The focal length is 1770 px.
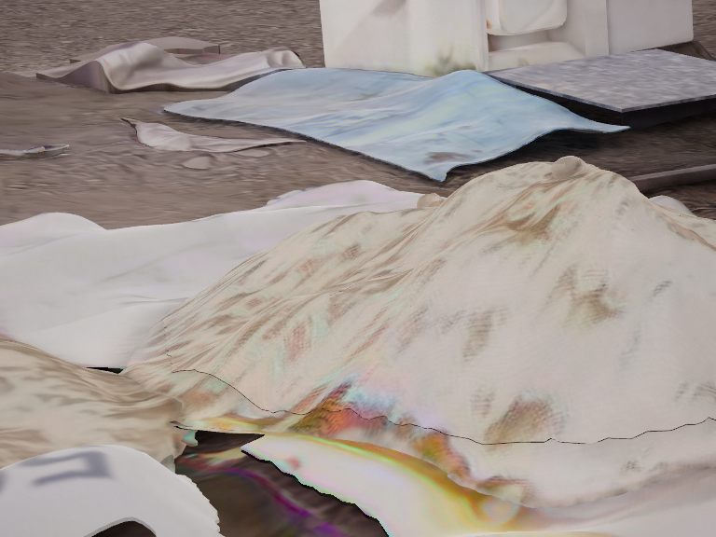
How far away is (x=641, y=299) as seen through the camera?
0.860 metres

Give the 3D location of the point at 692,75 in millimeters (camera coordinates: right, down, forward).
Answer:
(375, -217, 1989)

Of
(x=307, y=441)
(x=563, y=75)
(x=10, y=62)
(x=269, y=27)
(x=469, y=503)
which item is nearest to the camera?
(x=469, y=503)

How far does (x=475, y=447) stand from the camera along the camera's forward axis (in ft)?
2.663

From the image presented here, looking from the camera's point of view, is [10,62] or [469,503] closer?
[469,503]

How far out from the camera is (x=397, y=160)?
1742 mm

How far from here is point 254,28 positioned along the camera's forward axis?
2938mm

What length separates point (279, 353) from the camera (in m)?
0.923

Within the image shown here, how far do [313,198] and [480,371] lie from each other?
0.634 m

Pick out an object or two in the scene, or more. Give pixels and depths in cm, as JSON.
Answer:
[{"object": "long brownish-grey bar", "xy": [673, 179], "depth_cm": 152.4}]

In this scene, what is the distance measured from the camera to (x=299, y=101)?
2079mm

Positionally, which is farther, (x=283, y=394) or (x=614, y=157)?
(x=614, y=157)

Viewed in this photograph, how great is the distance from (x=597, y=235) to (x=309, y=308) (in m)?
0.156

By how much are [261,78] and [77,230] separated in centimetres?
90.4

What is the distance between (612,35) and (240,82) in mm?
464

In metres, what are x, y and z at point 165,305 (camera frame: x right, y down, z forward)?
(-0.128, 0.025, 1.184)

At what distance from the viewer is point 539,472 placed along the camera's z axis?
79.4cm

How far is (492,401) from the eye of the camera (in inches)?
32.88
